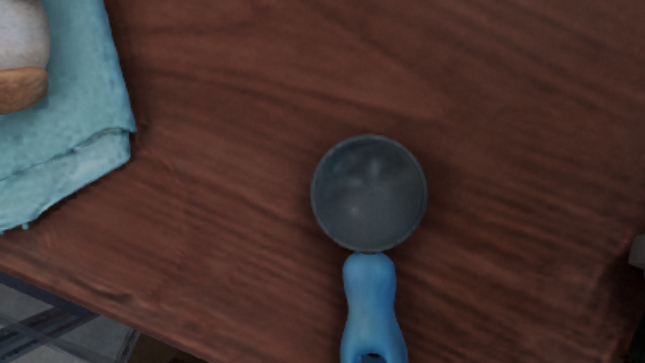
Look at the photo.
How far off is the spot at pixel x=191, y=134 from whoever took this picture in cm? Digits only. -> 18.5
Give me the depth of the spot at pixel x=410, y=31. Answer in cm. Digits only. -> 18.4
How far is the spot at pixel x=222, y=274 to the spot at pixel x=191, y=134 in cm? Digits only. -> 5.1
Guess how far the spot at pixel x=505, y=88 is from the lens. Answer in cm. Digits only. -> 18.2
